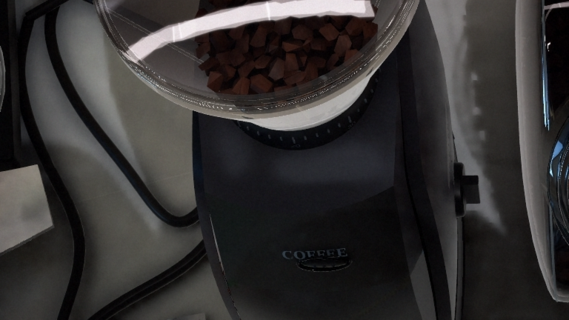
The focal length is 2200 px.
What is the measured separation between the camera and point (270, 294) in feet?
3.339

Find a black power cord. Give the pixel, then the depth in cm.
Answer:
(50, 28), 124.0 cm

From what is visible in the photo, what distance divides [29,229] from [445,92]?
0.234 metres

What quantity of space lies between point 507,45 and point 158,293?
23.2 centimetres

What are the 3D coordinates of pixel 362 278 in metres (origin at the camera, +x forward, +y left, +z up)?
(1.001, -0.036, -0.054)

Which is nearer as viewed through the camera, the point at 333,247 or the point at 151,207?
the point at 333,247

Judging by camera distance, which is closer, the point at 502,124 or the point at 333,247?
the point at 333,247

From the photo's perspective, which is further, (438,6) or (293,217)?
(438,6)

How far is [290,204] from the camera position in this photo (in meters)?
0.959

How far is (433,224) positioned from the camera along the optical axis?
100.6cm

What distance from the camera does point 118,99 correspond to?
48.23 inches

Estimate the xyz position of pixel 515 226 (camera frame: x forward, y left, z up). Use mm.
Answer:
(1162, -122, -35)

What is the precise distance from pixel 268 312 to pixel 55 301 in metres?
0.192

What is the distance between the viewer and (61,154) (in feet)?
3.997

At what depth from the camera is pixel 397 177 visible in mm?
958

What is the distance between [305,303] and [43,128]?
265 mm

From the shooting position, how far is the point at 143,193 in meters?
1.193

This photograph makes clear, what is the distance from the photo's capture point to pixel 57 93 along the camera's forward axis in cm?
123.2
